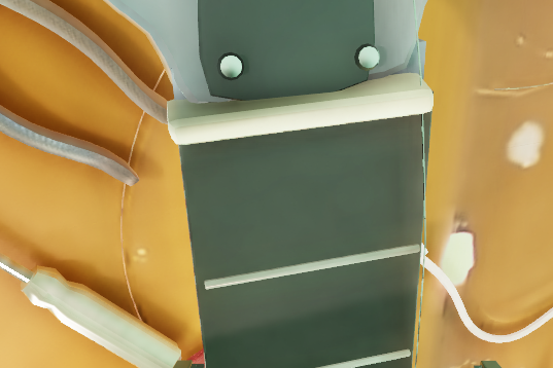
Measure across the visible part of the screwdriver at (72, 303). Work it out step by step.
Real span ≈ 1.5 cm
Endpoints: (62, 322), (84, 285)
Span in pixels = √((84 - 62)² + (322 - 285)²) = 43 px
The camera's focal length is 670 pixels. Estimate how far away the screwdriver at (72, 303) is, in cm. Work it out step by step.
Depth = focal length · real span / span in pixels = 670 · 1.5 / 43 = 23.4 cm
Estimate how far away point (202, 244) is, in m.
0.127
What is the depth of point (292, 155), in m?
0.121
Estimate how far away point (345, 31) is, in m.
0.114
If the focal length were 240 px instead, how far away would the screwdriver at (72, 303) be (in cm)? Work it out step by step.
Depth = focal length · real span / span in pixels = 240 · 1.5 / 43 = 8.4 cm
